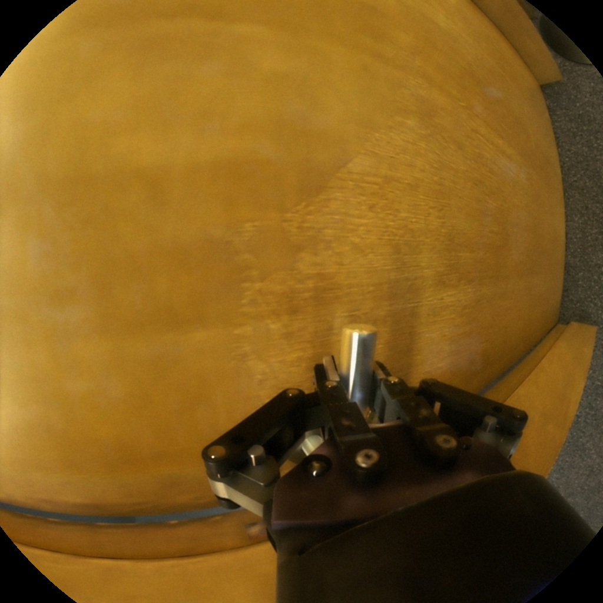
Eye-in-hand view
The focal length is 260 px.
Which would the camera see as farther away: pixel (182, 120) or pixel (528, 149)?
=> pixel (528, 149)
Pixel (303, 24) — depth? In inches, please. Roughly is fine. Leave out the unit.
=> 5
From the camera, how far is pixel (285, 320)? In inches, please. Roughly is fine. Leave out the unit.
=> 7
